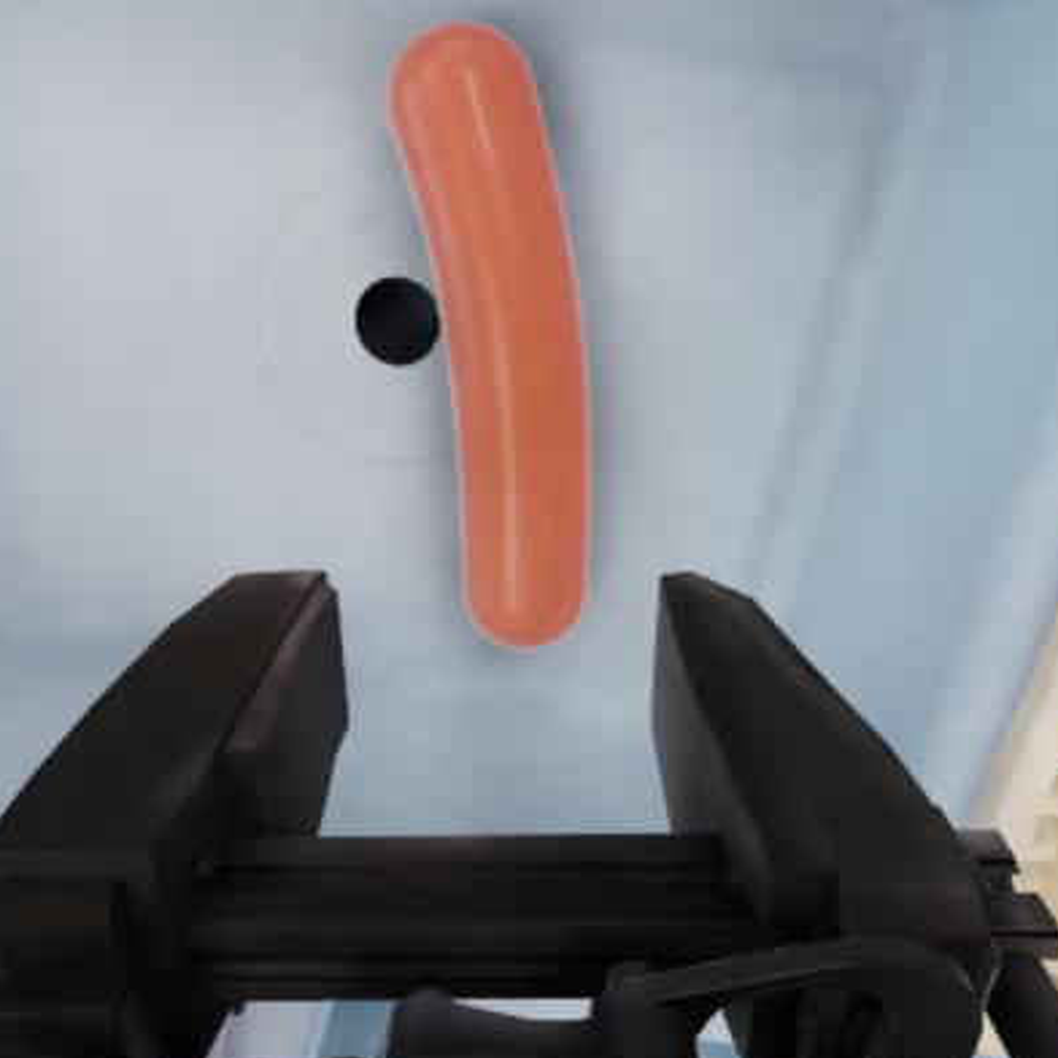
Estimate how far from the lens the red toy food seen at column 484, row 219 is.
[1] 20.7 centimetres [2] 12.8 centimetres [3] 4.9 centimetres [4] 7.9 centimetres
[2] 12.8 centimetres
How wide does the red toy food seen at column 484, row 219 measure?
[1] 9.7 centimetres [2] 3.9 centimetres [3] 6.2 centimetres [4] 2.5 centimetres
[4] 2.5 centimetres
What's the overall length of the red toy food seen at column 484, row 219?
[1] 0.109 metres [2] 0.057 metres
[1] 0.109 metres
